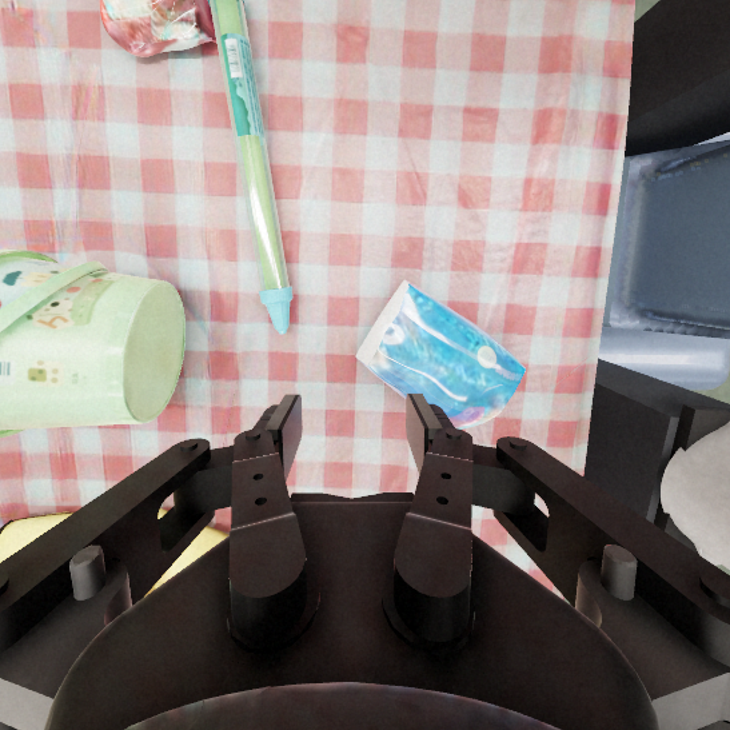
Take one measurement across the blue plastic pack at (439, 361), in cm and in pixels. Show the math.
Actual size ~ 13.4 cm
Endpoints: (377, 320), (505, 405)
Size in the image = sqrt((505 - 377)**2 + (405 - 320)**2) = 154 px
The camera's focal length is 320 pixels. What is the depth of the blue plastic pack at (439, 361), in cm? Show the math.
Depth = focal length * actual size / size in the image = 320 * 13.4 / 154 = 27.8 cm
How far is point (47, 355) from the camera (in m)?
0.207
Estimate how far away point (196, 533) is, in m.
0.096
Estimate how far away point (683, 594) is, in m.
0.054
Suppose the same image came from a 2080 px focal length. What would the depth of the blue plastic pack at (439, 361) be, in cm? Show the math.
Depth = focal length * actual size / size in the image = 2080 * 13.4 / 154 = 181.0 cm
